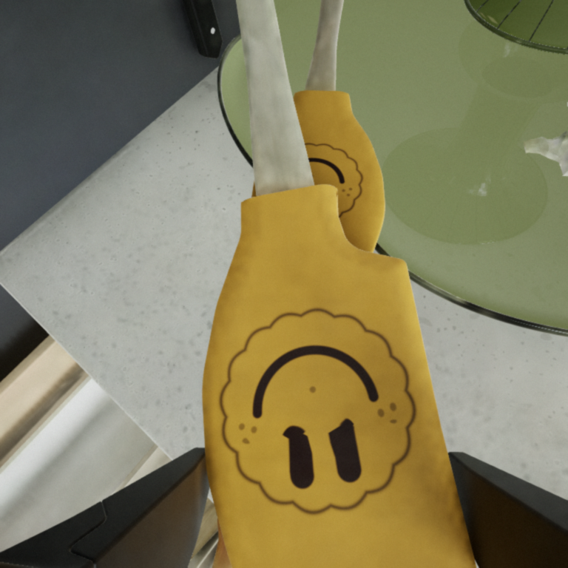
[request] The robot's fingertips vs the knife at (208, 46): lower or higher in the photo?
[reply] Lower
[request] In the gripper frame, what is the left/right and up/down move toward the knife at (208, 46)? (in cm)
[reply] Left: 8.2cm and up: 23.5cm
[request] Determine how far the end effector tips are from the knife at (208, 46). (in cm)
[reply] About 34.8cm
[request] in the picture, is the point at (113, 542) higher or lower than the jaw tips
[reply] Lower
